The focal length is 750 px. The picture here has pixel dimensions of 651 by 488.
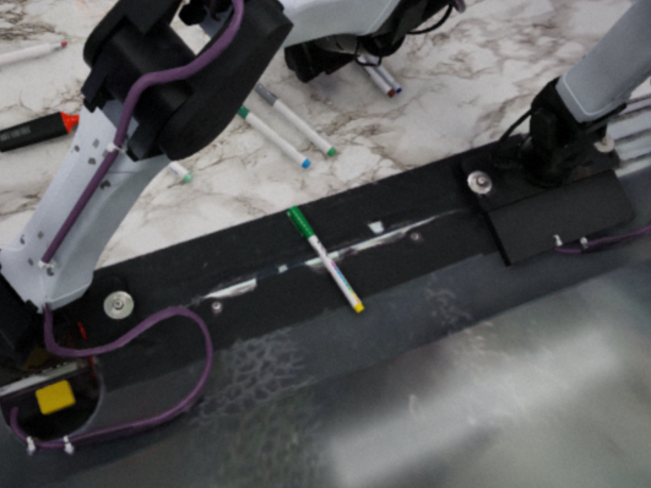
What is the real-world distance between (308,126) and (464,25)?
267 mm

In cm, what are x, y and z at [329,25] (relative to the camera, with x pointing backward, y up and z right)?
(-58.4, 17.0, 0.3)

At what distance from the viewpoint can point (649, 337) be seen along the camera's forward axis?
887mm

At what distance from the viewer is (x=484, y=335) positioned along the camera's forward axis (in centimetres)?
85.6

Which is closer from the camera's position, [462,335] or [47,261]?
[47,261]

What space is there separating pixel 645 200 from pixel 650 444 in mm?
302

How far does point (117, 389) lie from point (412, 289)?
33.8 cm

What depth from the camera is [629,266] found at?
2.988 feet

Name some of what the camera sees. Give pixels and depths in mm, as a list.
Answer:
- green capped white pen (319, 251): 847 mm

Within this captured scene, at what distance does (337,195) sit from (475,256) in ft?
0.582

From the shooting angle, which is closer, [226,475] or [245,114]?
[226,475]

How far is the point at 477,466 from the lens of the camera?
31.92 inches

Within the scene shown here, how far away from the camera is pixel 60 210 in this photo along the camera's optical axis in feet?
1.876

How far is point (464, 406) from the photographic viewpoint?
0.828m

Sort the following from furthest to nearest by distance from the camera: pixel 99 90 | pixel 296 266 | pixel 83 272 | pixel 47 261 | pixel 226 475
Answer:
pixel 296 266 → pixel 226 475 → pixel 83 272 → pixel 47 261 → pixel 99 90

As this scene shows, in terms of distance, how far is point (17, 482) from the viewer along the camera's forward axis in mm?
740

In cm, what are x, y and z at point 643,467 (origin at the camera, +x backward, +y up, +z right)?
(-83.8, -25.3, 35.9)

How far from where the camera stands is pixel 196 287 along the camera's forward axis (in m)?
0.822
